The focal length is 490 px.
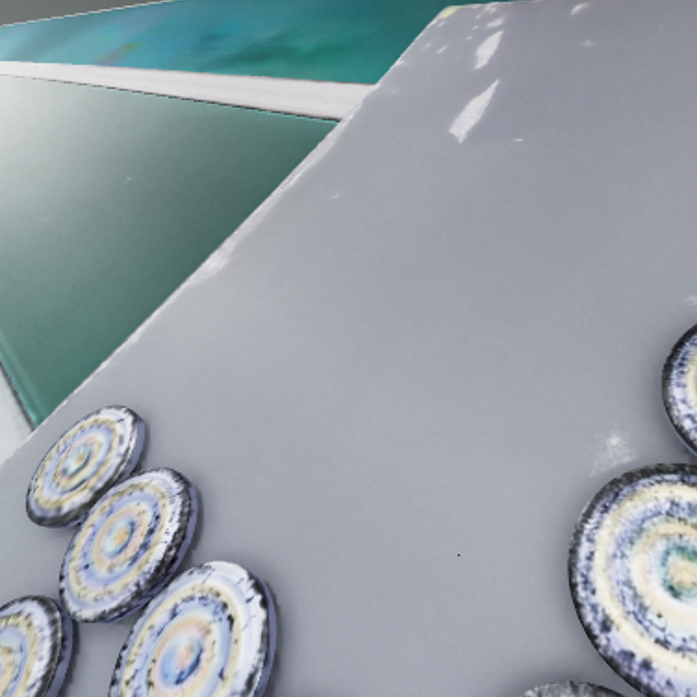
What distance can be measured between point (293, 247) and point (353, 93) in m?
0.158

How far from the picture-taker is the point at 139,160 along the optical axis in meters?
0.453

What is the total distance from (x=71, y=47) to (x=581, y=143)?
109.1 centimetres

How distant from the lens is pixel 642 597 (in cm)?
8.5

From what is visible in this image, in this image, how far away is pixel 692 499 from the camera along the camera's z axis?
8.8 cm

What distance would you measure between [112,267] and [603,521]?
0.331m

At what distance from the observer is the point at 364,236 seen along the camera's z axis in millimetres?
216

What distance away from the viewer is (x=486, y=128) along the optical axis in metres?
0.214

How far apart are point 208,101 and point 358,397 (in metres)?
0.390

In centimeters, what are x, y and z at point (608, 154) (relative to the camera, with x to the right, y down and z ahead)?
(10.2, -7.5, 16.5)

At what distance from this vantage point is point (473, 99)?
9.13 inches

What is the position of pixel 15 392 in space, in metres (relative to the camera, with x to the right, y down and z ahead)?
(-0.163, 0.023, 0.312)

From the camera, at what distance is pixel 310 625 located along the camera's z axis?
0.431 ft

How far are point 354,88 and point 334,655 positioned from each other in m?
0.329

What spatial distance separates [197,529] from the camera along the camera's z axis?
17.1 cm

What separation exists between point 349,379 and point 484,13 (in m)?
0.244

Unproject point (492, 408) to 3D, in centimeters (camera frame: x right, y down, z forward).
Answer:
(4.6, 1.8, 13.6)

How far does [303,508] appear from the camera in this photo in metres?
0.153
